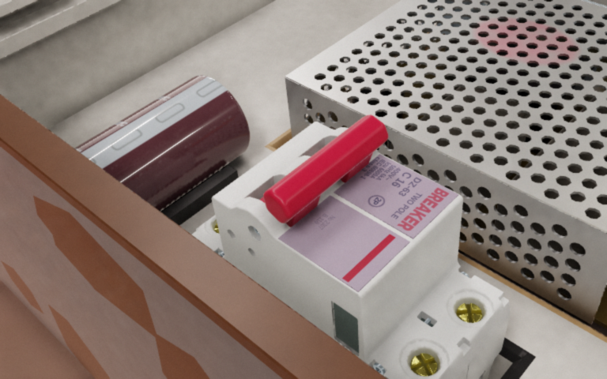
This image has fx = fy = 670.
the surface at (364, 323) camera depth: 13.5 centimetres
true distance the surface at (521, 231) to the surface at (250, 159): 9.5 centimetres
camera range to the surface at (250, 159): 23.1 centimetres
